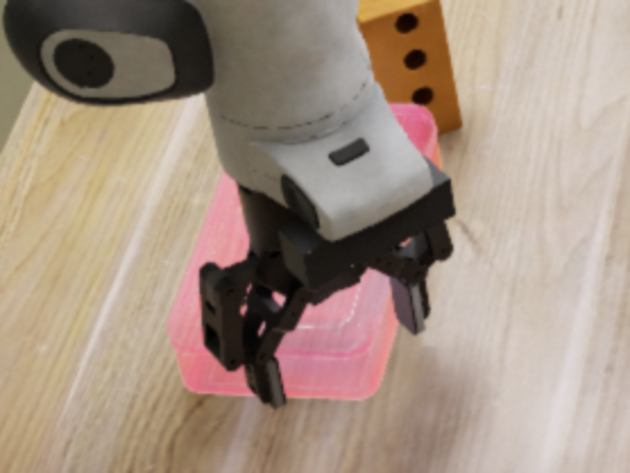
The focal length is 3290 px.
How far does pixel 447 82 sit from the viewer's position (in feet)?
6.50

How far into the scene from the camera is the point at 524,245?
1.92m

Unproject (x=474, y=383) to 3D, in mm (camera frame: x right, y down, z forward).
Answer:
(89, 82, 1835)

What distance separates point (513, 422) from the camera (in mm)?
1806

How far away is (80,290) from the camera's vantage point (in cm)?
195.1

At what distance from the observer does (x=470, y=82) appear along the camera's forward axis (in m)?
2.04

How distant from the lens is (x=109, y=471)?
6.002 feet

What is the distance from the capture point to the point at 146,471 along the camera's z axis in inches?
71.84

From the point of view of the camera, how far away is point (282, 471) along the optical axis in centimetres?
180.7

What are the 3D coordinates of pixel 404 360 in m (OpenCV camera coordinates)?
(0.051, 0.070, 1.858)

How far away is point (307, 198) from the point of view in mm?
1665
